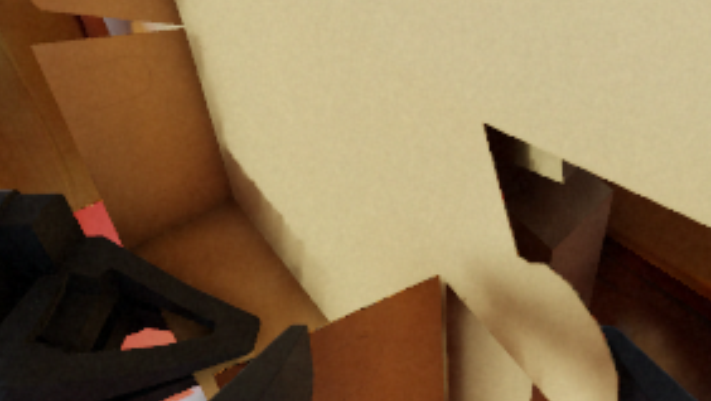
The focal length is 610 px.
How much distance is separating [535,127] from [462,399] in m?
0.111

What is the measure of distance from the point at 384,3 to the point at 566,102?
4.3cm

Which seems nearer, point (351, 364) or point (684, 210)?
point (684, 210)

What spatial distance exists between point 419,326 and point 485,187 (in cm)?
5.3

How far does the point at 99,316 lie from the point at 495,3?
216 millimetres

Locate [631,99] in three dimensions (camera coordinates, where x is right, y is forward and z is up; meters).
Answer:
(0.034, 0.069, 0.012)

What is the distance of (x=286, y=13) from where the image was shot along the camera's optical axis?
0.145 m

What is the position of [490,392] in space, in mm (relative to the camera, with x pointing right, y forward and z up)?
(35, 156, -47)

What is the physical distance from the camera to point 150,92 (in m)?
0.250

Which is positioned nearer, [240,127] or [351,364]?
[351,364]

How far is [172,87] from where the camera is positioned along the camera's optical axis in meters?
0.254

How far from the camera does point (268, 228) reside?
0.266m

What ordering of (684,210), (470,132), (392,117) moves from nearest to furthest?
(684,210) → (470,132) → (392,117)

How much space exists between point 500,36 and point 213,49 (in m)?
0.153

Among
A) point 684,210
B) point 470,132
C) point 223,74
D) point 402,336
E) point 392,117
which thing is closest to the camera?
point 684,210

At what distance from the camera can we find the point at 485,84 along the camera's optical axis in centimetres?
9.2

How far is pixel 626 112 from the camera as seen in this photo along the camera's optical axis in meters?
0.070

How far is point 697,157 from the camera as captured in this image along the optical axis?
64mm

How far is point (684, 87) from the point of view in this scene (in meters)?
0.062

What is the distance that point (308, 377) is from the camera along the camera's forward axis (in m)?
0.113

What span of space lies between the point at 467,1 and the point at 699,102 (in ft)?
0.128

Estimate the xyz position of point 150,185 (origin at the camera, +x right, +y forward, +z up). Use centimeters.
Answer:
(-8.5, 27.5, 0.8)

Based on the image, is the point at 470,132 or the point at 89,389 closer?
the point at 470,132
